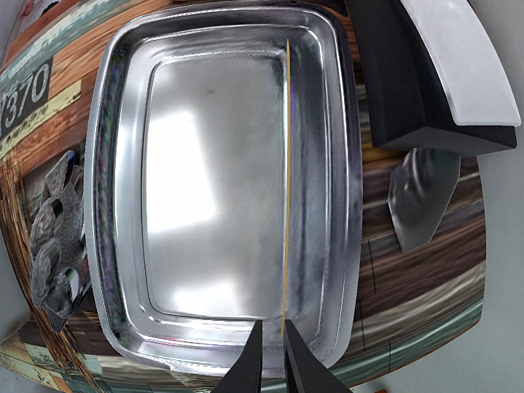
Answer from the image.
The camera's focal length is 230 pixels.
[request] Is the wooden skewer at pixel (x=288, y=167) rightward of where the gripper currently is?
Options: Yes | No
[reply] Yes
[request] Tell me the sideways offset of the dark grey pointed sheet at pixel (x=418, y=201) relative to the end effector.
Options: right 111 mm | left 111 mm
[reply] right 111 mm
[request] vertical gripper-frame offset to the steel tray at pixel (x=151, y=196)?
Options: down 49 mm | up 49 mm
[reply] up 49 mm
[request] left or right to line up w/ the spot at pixel (x=192, y=365)?
Options: left | right
[reply] left
[request] How far must I push the gripper forward so the fingertips line up with the dark grey pointed sheet at pixel (x=418, y=201)?
Options: 58 mm | 22 mm | 36 mm
[reply] 58 mm
[request] Looking at the image, how far left or right of the fingertips is the steel tray at pixel (x=151, y=196)?
Options: right 89 mm | left 89 mm
[reply] left 89 mm
[request] L/R offset to the spot at pixel (x=423, y=193) from the tips?
Options: left 116 mm | right 116 mm
[reply] right 116 mm
[request] Find the distance between the wooden skewer at pixel (x=288, y=167) and the camera.
Options: 49 mm | 160 mm | 89 mm | 27 mm
[reply] 160 mm
